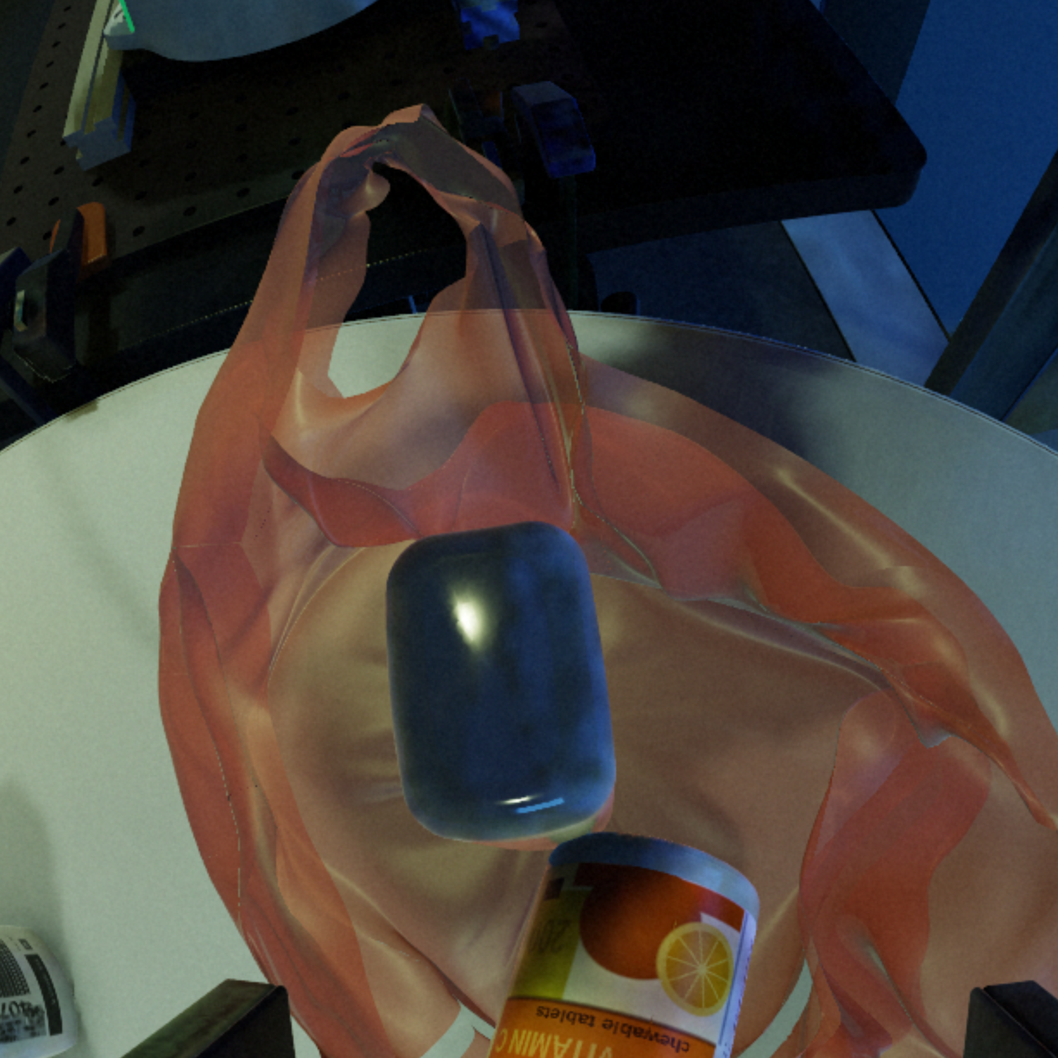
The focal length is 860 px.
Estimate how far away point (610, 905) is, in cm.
18.4
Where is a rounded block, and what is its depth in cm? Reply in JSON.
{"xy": [465, 722], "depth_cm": 15.2}
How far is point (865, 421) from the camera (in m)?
0.28
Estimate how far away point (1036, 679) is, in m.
0.26
